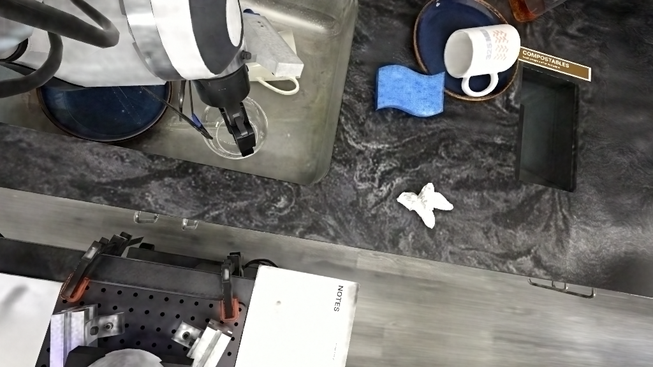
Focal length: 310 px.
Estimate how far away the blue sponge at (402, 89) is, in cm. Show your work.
Real size ≈ 11.8 cm
Edge pixels: (376, 86), (443, 95)
Apparent size = √((443 − 376)² + (95 − 86)²) = 68 px
Depth = focal length × real size ÷ apparent size = 310 × 11.8 ÷ 68 = 53.8 cm
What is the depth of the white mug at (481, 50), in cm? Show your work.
Real size ≈ 11.7 cm
Edge pixels: (479, 26), (487, 93)
Apparent size = √((487 − 479)² + (93 − 26)²) = 67 px
Depth = focal length × real size ÷ apparent size = 310 × 11.7 ÷ 67 = 54.1 cm
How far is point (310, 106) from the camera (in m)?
0.67
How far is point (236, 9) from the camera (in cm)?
28.3
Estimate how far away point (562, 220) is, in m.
0.60
